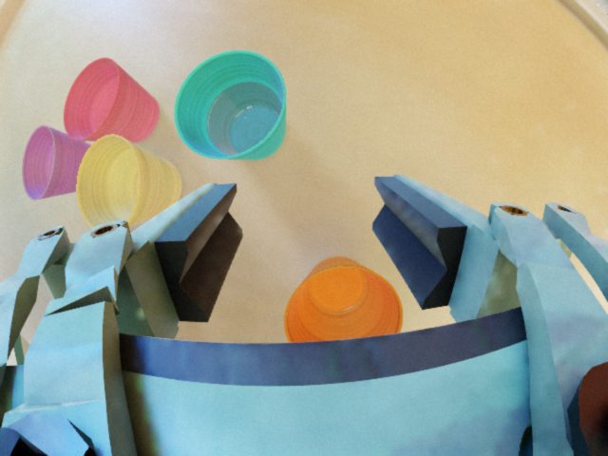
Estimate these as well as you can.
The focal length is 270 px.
**Question:** Any idea how far the pink plastic cup near (123, 104) is from the teal-blue plastic cup near (218, 102)?
[A] 0.161m
[B] 0.083m
**Answer:** [B] 0.083m

**Question:** Any idea how far pixel (348, 112) is from pixel (223, 41)?
[A] 0.155m
[B] 0.584m
[C] 0.301m
[D] 1.136m
**Answer:** [A] 0.155m

**Question:** Any idea how far pixel (306, 7) is from pixel (463, 18)?
[A] 0.872m
[B] 0.399m
[C] 0.183m
**Answer:** [C] 0.183m

